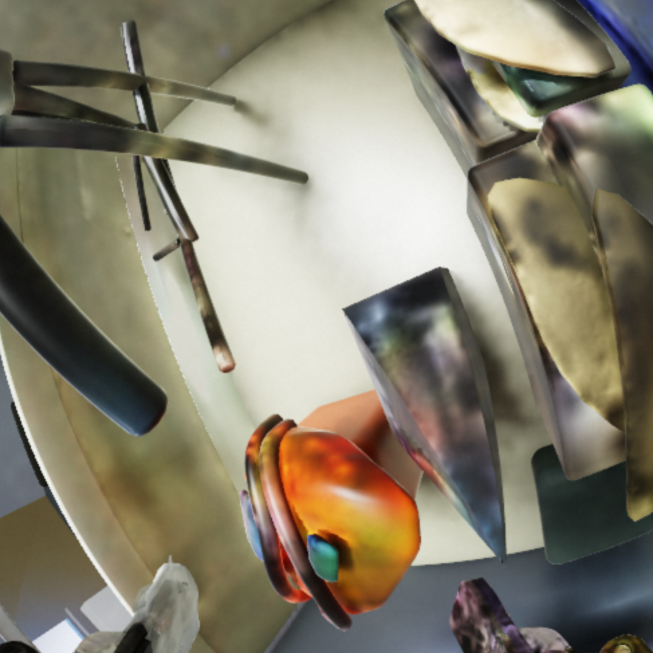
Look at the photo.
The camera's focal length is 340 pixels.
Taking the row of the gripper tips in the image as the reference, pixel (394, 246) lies above it.
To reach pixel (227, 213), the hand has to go left.
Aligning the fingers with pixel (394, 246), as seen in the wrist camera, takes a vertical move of 0.14 metres up.
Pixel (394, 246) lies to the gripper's right.
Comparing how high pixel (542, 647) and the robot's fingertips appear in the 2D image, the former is lower.
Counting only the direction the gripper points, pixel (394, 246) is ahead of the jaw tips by 0.10 metres.
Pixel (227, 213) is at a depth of 0.25 metres.
